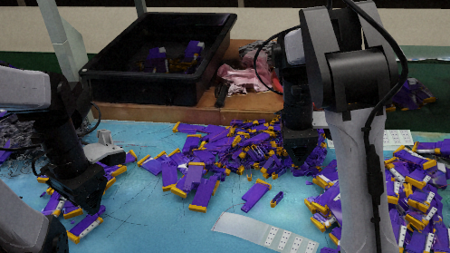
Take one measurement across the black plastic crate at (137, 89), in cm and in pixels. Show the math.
Physical size: about 34.6 cm
Edge pixels: (94, 57), (221, 59)
Size in pixels = sqrt((221 - 94)^2 + (59 - 57)^2) = 127 px
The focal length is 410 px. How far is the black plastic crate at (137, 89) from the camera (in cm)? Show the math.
Depth = focal length * physical size / size in pixels = 410 * 34.6 / 127 = 111.7 cm
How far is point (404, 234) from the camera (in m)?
0.709
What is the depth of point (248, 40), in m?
1.350
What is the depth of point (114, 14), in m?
1.785
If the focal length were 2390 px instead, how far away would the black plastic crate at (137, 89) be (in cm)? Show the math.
Depth = focal length * physical size / size in pixels = 2390 * 34.6 / 127 = 651.1 cm
